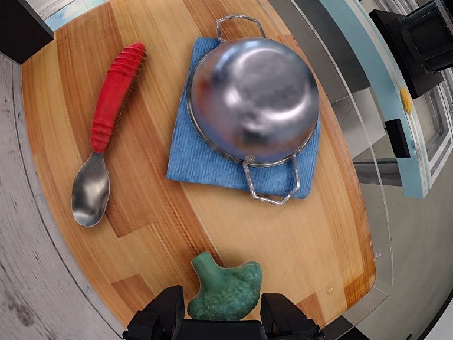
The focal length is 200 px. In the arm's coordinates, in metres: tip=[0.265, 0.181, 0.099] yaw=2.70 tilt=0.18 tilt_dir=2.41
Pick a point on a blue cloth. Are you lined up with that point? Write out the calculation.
Blue cloth: pixel (219, 172)
Where the gripper would land: (218, 288)
Offset right in the image ≈ 0.000 m
Offset up in the image ≈ 0.086 m
Image right, in the arm's axes = (cos(yaw), sin(yaw)) = (cos(2.70), sin(2.70)) = (-0.904, 0.427)
Image up, in the arm's axes = (-sin(yaw), cos(yaw)) = (-0.427, -0.904)
Move = offset right × image right + offset up × image up = 0.000 × (-0.904, 0.427) + 0.086 × (-0.427, -0.904) = (-0.037, -0.078) m
Goal = tip + move = (0.265, 0.181) + (-0.037, -0.078) = (0.228, 0.103) m
Length of the move = √((-0.037)² + (-0.078)²) = 0.086 m
Lined up (within 0.02 m)? 0.086 ≥ 0.02, so no
